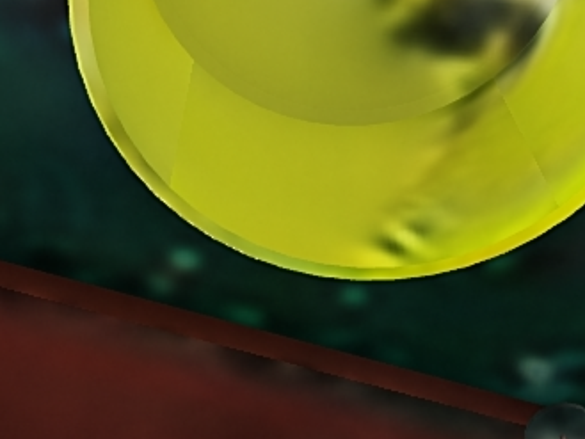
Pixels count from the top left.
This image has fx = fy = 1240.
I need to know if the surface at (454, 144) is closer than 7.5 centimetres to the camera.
no
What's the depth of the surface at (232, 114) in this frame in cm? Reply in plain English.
From where the picture was taken, the surface at (232, 114) is about 10.1 centimetres away.
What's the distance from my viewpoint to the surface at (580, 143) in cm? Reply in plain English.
The distance from the camera to the surface at (580, 143) is 8.8 centimetres.
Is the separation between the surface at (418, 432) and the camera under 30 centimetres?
yes
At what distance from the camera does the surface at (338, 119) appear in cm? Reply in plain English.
In camera coordinates, the surface at (338, 119) has a depth of 10.7 centimetres.
